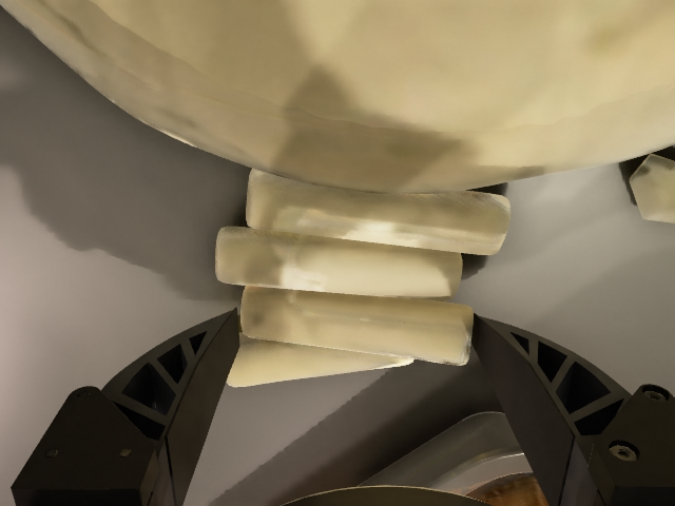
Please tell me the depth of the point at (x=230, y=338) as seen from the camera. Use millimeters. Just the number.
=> 196
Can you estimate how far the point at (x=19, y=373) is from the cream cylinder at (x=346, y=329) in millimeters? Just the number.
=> 141
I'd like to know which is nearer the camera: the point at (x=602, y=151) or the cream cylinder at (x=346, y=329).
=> point at (x=602, y=151)
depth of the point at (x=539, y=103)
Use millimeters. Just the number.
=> 147
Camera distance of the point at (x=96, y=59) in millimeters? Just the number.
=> 145
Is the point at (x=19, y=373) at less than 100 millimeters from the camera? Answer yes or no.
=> no
